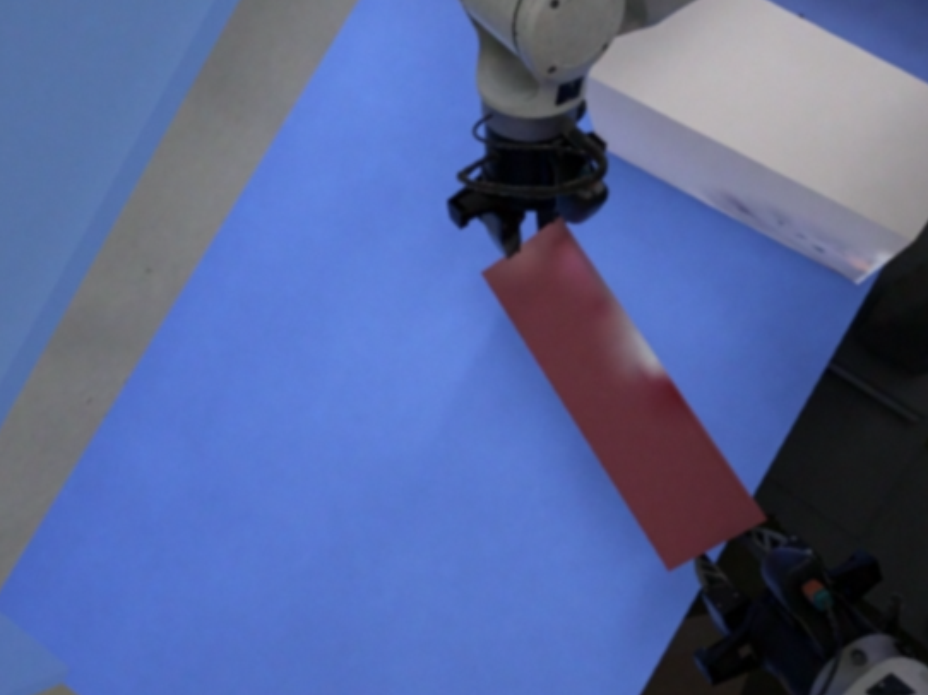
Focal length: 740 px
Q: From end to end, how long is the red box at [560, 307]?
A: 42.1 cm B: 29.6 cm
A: B
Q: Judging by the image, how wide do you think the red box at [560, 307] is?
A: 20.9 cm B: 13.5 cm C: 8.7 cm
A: C
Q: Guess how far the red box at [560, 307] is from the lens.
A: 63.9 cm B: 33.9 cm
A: A
